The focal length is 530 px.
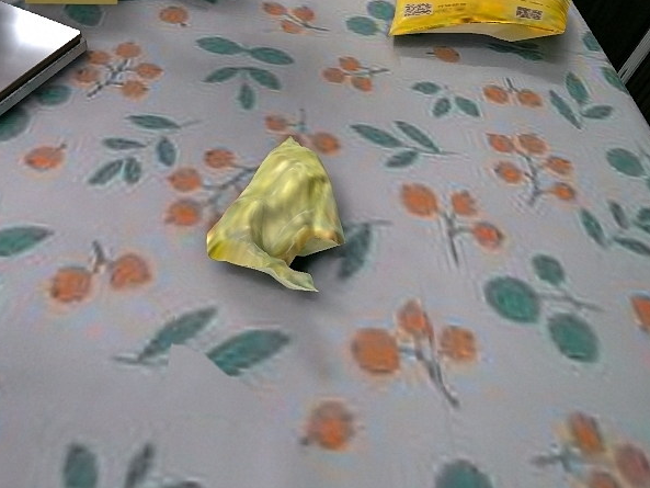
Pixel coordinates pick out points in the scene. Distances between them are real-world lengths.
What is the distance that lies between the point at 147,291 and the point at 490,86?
0.339 m

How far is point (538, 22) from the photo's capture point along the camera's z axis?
46.7cm

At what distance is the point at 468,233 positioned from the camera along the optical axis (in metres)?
0.352

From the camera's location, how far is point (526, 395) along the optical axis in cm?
28.6

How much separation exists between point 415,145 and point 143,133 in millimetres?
195

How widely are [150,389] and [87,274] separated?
0.077m

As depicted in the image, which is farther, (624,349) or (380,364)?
(624,349)

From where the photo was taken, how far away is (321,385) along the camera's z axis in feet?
0.888

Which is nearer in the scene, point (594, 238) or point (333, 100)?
point (594, 238)

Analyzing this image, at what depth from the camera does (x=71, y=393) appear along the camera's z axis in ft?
0.816

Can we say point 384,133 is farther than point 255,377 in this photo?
Yes

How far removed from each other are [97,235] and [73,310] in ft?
0.163

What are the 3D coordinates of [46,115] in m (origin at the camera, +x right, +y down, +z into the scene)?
(-0.186, -0.086, 0.355)

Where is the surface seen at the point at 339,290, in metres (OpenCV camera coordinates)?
(0.008, 0.027, 0.308)

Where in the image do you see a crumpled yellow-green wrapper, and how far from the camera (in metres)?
[268,240], 0.295 metres

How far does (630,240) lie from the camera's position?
373 mm

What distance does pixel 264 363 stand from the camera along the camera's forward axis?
27.3cm

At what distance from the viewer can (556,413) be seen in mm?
282
